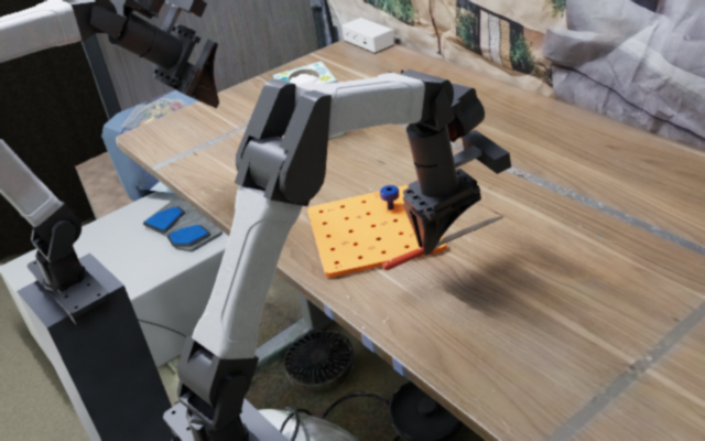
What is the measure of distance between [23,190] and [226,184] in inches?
17.08

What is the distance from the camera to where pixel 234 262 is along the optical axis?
903 millimetres

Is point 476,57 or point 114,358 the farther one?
point 476,57

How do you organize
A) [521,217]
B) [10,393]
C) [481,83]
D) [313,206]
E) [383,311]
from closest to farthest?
[383,311], [521,217], [313,206], [481,83], [10,393]

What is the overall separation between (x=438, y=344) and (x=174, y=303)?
1390 millimetres

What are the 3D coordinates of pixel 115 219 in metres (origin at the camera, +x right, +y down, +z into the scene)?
(-0.786, -0.002, 2.588)

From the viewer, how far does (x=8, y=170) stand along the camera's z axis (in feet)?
3.856

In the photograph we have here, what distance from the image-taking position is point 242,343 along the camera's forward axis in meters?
0.918

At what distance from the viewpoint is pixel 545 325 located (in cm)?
110.9

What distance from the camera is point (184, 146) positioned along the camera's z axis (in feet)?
5.614

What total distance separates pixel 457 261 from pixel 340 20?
1.223 metres

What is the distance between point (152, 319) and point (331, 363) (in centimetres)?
54.7

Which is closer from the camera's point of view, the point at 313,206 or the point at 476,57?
the point at 313,206

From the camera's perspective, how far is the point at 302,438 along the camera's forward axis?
65.32 inches

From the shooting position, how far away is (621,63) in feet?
4.906

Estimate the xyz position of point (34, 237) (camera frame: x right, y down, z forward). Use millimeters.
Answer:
(-530, 28, 1303)

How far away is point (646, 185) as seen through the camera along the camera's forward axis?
1.353 meters
